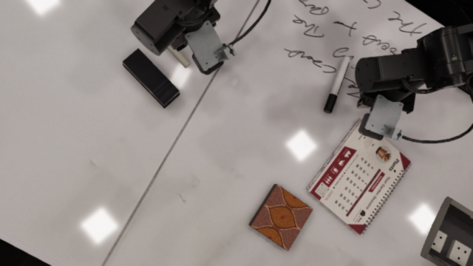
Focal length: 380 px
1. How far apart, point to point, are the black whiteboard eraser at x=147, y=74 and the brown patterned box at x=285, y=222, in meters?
Measured point to point, the black whiteboard eraser at x=147, y=74 and the brown patterned box at x=285, y=222 are 0.414 meters apart.
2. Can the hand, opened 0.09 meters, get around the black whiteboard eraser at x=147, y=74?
Yes
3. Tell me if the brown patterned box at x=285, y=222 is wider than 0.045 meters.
Yes
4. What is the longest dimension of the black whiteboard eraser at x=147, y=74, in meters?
The physical length of the black whiteboard eraser at x=147, y=74 comes to roughly 0.125 meters.
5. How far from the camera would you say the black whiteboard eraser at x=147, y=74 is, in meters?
The distance from the camera to the black whiteboard eraser at x=147, y=74 comes out to 0.767 meters.
